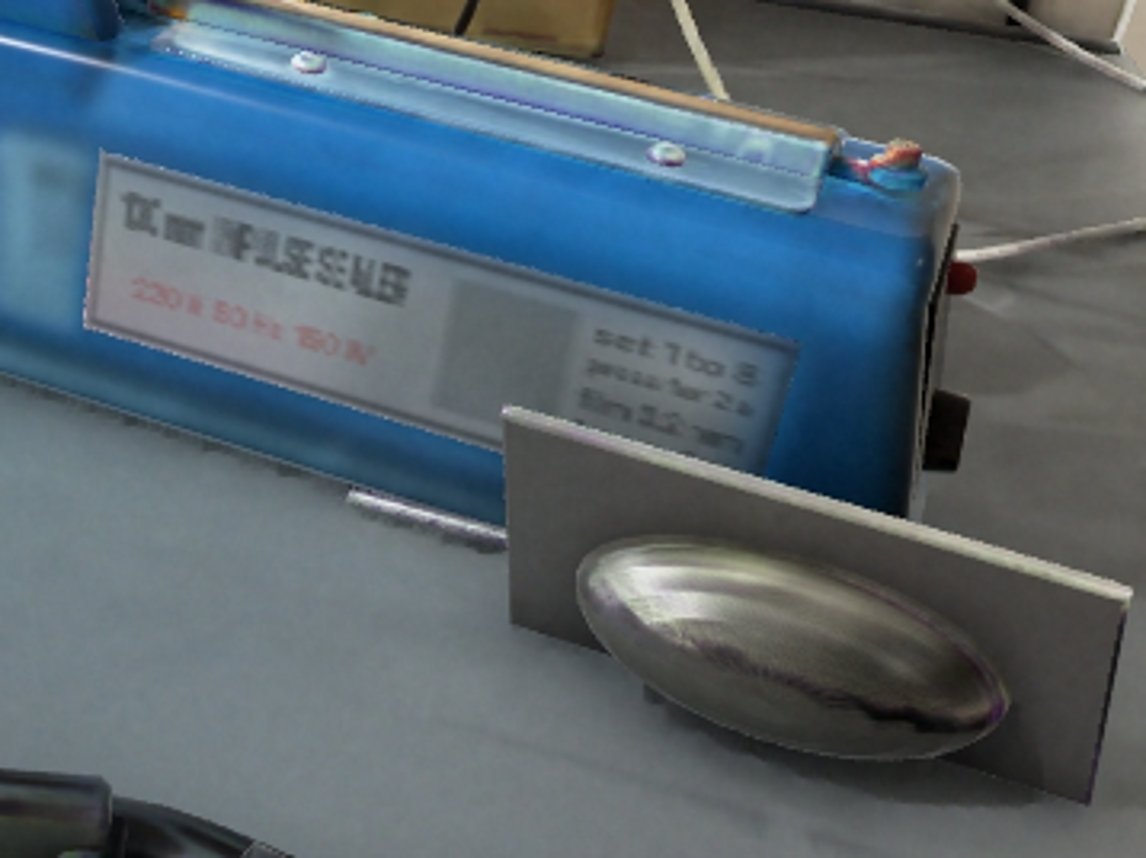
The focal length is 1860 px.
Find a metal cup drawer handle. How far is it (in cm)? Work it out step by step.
Location: (862, 667)
Edge pixels: (506, 534), (1107, 709)
Size in pixels = √((1107 - 506)² + (709 - 534)²) = 626 px
Physical size ≈ 10.4 cm
Depth = focal length × physical size / size in pixels = 1860 × 10.4 / 626 = 30.9 cm
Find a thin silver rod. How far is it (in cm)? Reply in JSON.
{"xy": [427, 517], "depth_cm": 36.7}
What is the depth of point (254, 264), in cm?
36.5
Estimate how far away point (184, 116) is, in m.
0.359
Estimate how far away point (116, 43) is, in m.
0.365
